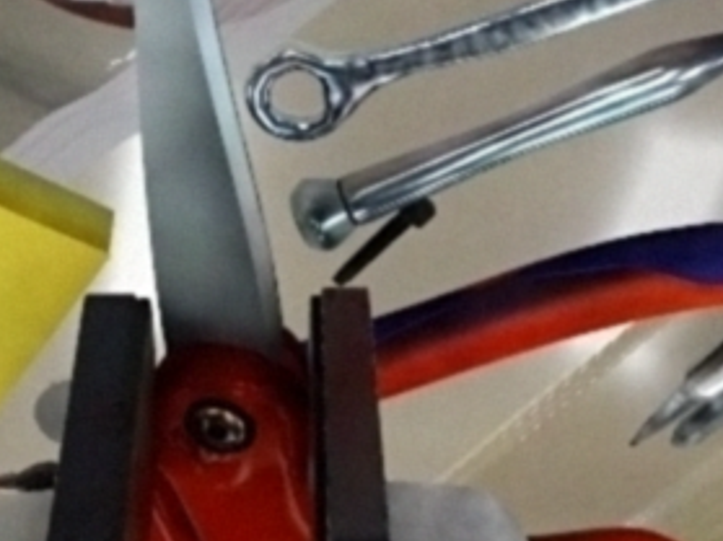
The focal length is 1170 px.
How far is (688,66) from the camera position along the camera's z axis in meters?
0.156

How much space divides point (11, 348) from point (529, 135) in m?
0.081

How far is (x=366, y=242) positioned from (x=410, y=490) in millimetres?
70

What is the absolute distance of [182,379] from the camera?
125 millimetres

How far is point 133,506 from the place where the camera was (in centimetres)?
10.8

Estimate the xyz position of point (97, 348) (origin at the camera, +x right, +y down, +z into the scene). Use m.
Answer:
(-0.027, 0.008, 0.118)

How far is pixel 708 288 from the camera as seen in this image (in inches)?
6.76

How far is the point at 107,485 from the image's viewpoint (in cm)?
10.4

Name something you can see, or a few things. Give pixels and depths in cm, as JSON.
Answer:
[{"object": "small wrench", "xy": [340, 97], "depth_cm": 15.7}, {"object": "small cutting pliers", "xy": [636, 262], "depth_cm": 17.2}]

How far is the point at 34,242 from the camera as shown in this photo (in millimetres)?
157

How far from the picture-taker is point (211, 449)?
131 mm

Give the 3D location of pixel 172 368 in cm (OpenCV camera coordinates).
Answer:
(-2.1, 1.1, 12.6)

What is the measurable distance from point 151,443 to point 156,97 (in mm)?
39

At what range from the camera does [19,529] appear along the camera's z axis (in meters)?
0.104
